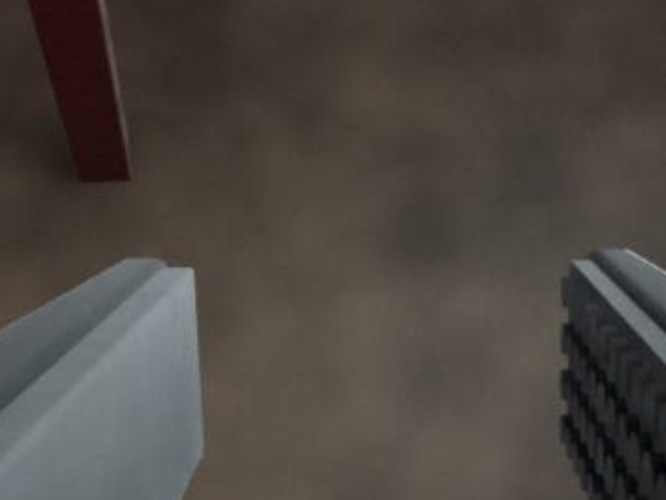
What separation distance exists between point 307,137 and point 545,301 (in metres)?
0.300

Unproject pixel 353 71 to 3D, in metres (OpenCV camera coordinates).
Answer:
(0.023, -0.193, 1.160)

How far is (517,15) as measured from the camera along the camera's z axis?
120.8 centimetres

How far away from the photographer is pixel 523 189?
1129mm

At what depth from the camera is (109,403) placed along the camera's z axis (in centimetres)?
7.7

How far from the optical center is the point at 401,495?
0.999 m

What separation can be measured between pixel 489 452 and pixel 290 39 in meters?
0.488

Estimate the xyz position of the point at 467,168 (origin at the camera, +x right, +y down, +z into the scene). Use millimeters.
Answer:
(143, -86, 1131)

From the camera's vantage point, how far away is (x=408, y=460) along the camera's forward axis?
39.84 inches

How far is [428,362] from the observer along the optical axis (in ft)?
3.442

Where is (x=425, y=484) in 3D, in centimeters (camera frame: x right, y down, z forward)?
(8.8, 22.2, 100.5)

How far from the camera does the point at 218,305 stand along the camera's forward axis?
41.33 inches

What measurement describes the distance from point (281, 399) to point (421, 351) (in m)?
0.146

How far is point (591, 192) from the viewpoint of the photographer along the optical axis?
1.135m

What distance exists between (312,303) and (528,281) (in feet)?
0.734

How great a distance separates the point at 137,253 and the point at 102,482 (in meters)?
1.001

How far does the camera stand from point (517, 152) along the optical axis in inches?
45.04
